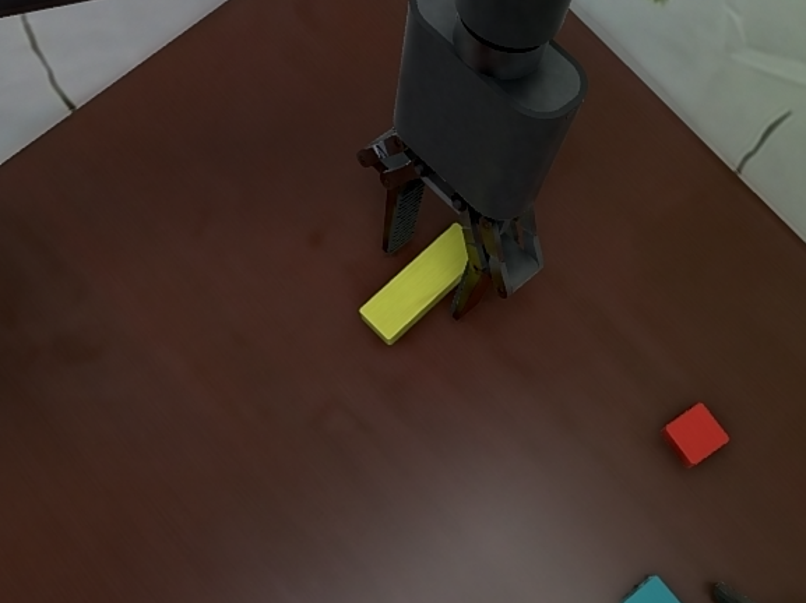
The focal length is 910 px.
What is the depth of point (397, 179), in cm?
50.8
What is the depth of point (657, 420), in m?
0.582
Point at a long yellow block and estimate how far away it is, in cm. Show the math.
Pixel: (423, 271)
Opposite edges: (406, 267), (437, 301)
Apparent size = sqrt((437 - 406)**2 + (301 - 267)**2) = 46 px
Physical size ~ 3.0 cm
Distance = focal length * physical size / apparent size = 910 * 3.0 / 46 = 59.3 cm
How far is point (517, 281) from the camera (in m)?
0.503
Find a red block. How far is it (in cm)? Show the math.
Pixel: (707, 437)
Opposite edges: (673, 450), (715, 420)
Apparent size = sqrt((715 - 673)**2 + (450 - 420)**2) = 52 px
Physical size ~ 3.2 cm
Distance = focal length * physical size / apparent size = 910 * 3.2 / 52 = 56.0 cm
